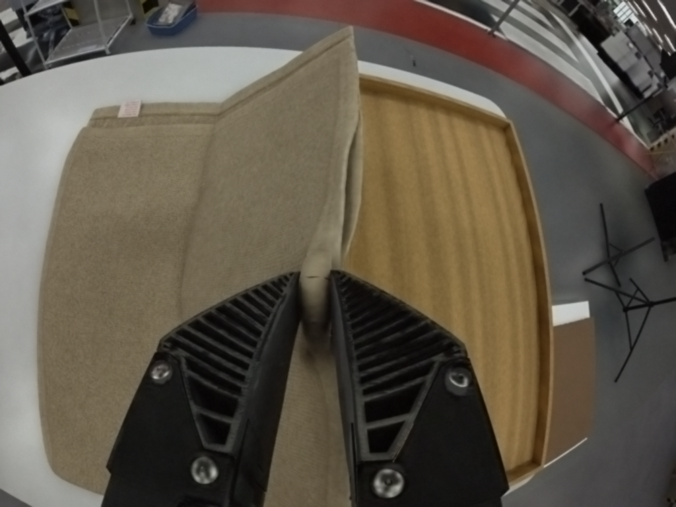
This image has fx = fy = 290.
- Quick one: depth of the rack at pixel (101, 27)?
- Approx. 870 millimeters
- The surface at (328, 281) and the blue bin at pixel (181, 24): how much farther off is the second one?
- Approx. 1104 millimeters
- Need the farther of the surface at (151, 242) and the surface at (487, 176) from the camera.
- The surface at (487, 176)
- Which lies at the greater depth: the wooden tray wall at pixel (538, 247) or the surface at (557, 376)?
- The surface at (557, 376)
